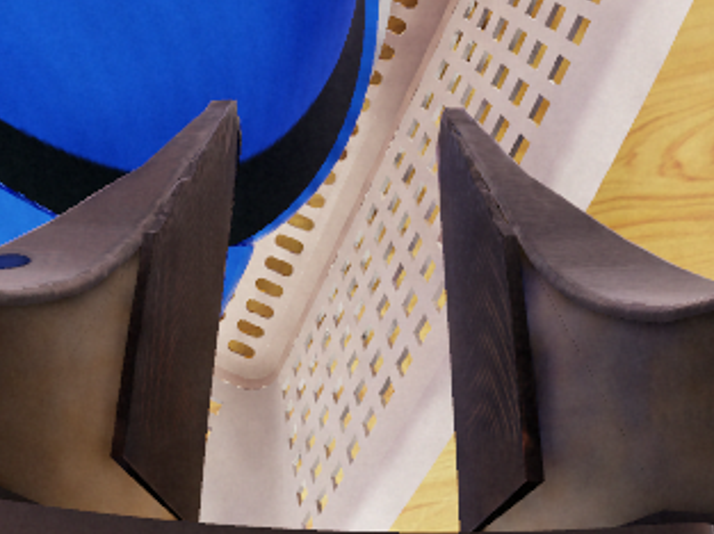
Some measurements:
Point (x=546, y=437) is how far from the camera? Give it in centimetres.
Point (x=546, y=437) sits about 8.0 cm away.
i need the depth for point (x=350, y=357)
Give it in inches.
It's 9.9 in away.
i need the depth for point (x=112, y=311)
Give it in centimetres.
Looks like 7.8 cm.
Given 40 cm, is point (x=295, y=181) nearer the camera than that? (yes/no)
Yes.
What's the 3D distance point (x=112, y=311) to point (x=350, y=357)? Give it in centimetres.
~17.8 cm
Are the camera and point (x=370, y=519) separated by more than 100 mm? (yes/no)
Yes.
